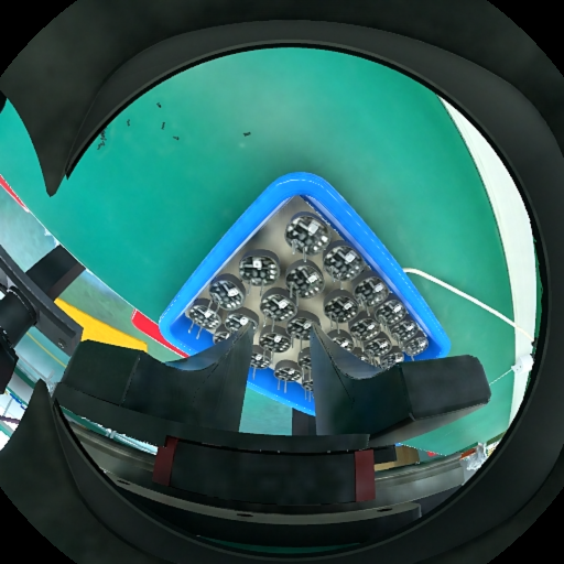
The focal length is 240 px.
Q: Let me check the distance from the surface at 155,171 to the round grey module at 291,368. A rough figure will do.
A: That's roughly 20 cm.
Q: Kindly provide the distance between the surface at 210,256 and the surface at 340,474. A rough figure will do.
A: That's roughly 13 cm.
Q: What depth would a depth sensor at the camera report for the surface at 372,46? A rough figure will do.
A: That's 1 cm.
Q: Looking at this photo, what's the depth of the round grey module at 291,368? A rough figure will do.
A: Estimated at 22 cm.
